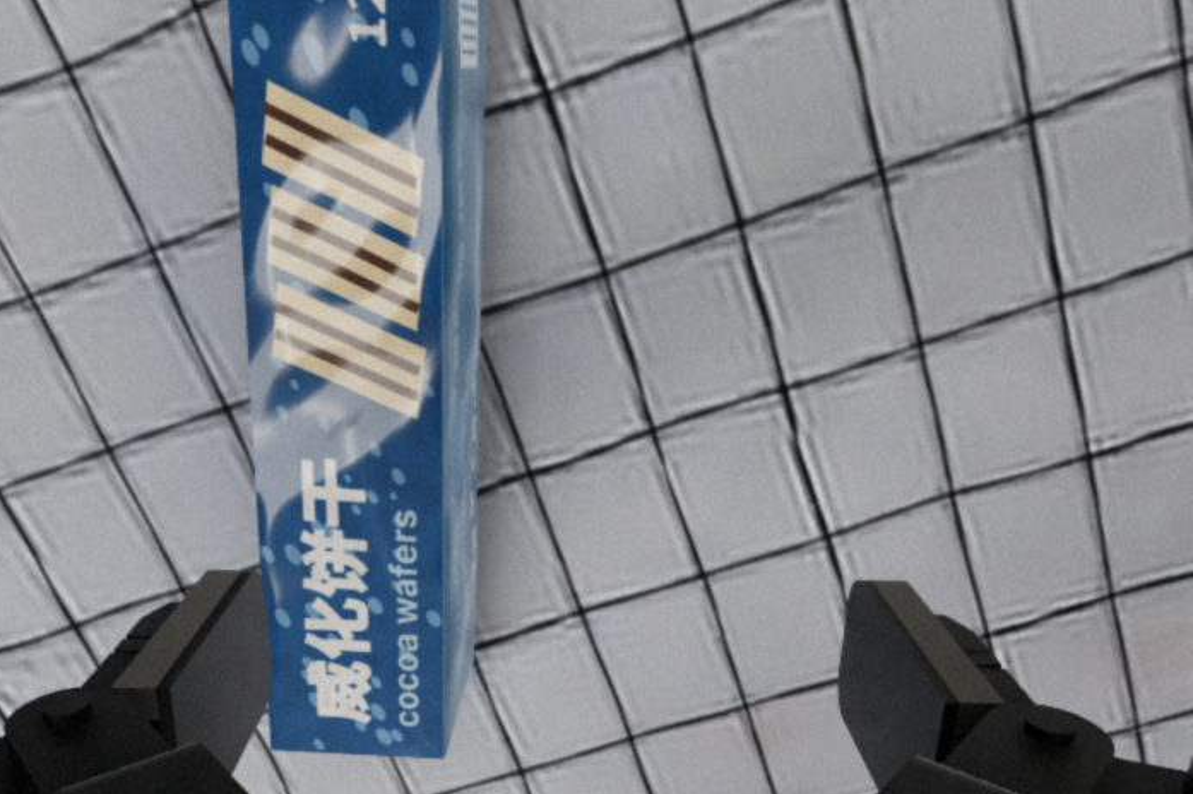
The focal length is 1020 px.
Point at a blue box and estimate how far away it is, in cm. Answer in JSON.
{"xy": [384, 302], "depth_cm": 23.4}
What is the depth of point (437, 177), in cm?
22.4
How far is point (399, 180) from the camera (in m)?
0.224
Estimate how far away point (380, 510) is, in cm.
25.2
